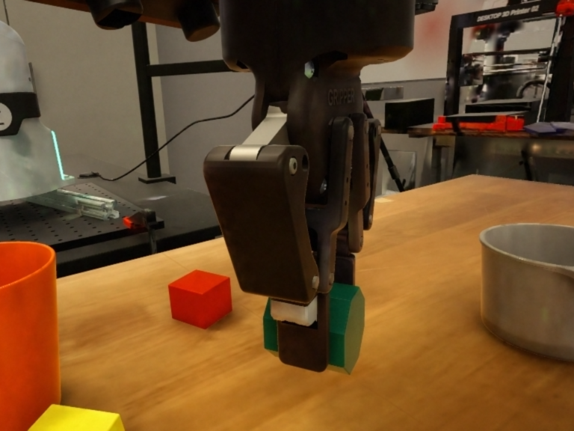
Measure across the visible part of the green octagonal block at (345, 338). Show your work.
Real size ≈ 3.9 cm
Opposite edges: (344, 373), (348, 285)
Apparent size = √((348 − 344)² + (373 − 285)²) = 88 px
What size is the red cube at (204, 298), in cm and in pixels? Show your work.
Real size ≈ 4.5 cm
Opposite edges: (169, 301), (231, 296)
Apparent size = √((231 − 169)² + (301 − 296)²) = 62 px
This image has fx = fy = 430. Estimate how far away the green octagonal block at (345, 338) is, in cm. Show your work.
Depth = focal length × real size ÷ apparent size = 430 × 3.9 ÷ 88 = 19.1 cm
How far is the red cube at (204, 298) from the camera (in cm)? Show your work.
Depth = focal length × real size ÷ apparent size = 430 × 4.5 ÷ 62 = 31.2 cm
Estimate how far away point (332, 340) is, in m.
0.18
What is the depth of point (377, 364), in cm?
25.4
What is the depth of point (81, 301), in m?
0.35
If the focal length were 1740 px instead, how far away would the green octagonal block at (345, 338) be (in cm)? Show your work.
Depth = focal length × real size ÷ apparent size = 1740 × 3.9 ÷ 88 = 77.1 cm
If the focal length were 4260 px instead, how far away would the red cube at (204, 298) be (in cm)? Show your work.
Depth = focal length × real size ÷ apparent size = 4260 × 4.5 ÷ 62 = 309.2 cm
